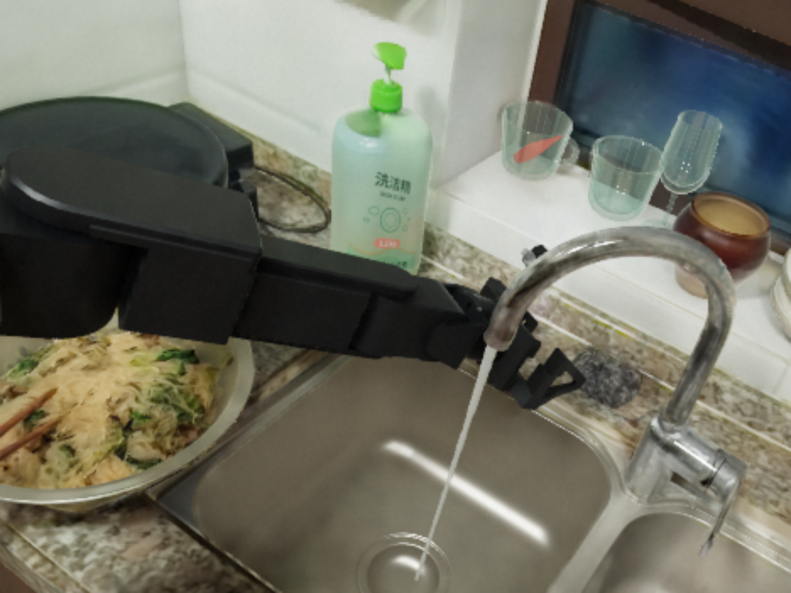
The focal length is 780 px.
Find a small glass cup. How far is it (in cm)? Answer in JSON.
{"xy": [629, 176], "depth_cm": 95.2}
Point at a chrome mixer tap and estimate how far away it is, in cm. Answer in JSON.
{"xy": [693, 463], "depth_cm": 76.8}
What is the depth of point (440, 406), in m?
1.004
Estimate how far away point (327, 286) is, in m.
0.631
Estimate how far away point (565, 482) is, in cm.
94.6
